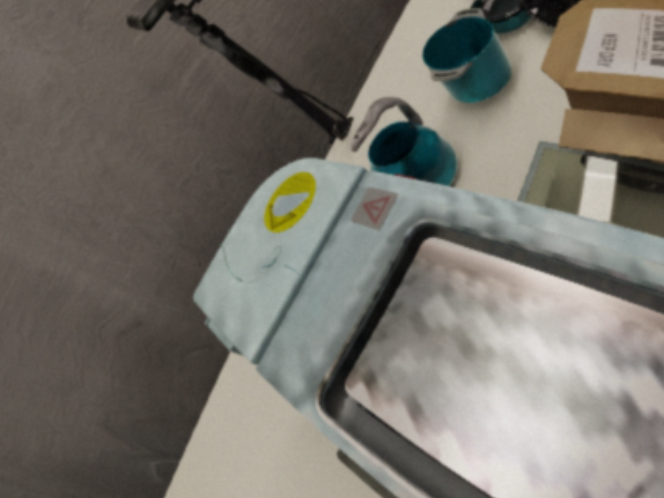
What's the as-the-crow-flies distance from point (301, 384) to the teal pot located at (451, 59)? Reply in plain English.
My estimate is 0.547 meters.
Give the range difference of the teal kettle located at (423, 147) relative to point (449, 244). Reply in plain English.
0.243 meters more distance.
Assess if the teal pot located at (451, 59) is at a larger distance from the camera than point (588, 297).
Yep
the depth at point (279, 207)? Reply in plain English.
0.366 meters.
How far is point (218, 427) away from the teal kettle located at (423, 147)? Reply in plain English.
About 0.515 meters, straight-line.
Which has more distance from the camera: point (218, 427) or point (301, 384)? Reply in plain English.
Point (218, 427) is further away.
